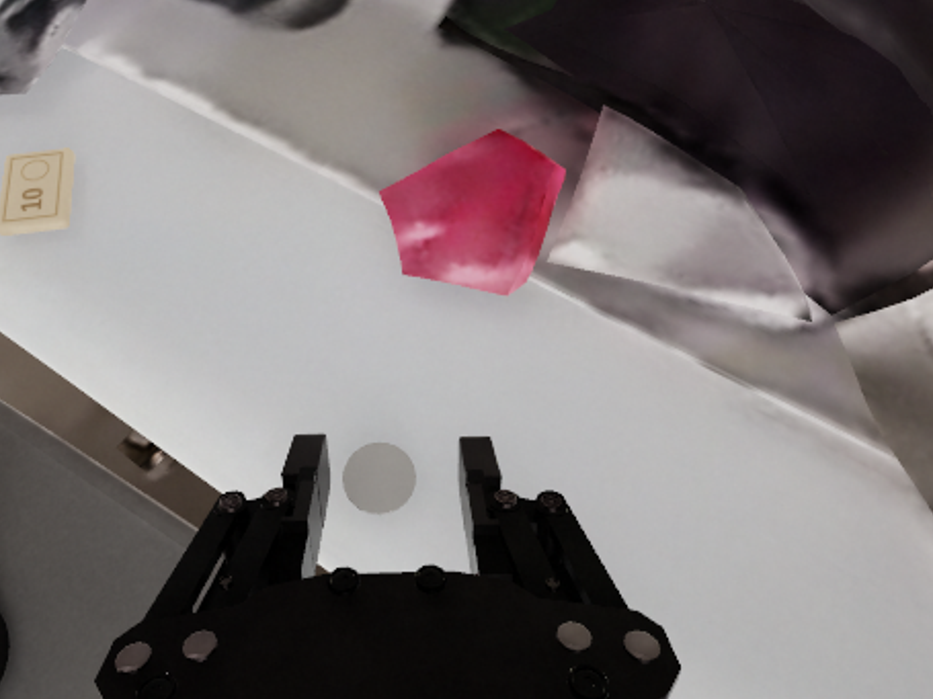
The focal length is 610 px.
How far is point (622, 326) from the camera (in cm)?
21.3
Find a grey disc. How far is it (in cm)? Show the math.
Pixel: (368, 478)
Endpoints: (342, 478), (415, 478)
Span in pixels = 415 − 342 = 73 px
Physical span ≈ 2.3 cm
Distance = focal length × physical span ÷ span in pixels = 610 × 2.3 ÷ 73 = 19.2 cm
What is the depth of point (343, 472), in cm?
19.1
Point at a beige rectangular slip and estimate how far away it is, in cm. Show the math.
Pixel: (27, 185)
Endpoints: (2, 189), (71, 194)
Span in pixels = √((71 − 2)² + (194 − 189)²) = 69 px
Physical span ≈ 2.6 cm
Distance = focal length × physical span ÷ span in pixels = 610 × 2.6 ÷ 69 = 23.0 cm
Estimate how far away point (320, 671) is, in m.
0.09
